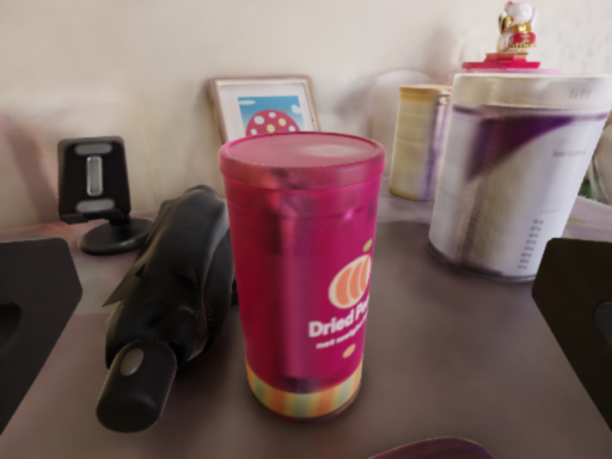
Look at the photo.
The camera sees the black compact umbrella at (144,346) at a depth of 184 mm.
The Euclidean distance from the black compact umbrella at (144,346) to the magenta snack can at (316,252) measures 116 mm.
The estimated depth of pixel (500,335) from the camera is 263 mm.
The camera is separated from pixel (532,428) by 196 mm.
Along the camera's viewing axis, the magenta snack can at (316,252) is 145 mm out.
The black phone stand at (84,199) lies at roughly 352 mm from the camera.
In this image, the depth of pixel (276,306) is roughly 161 mm.
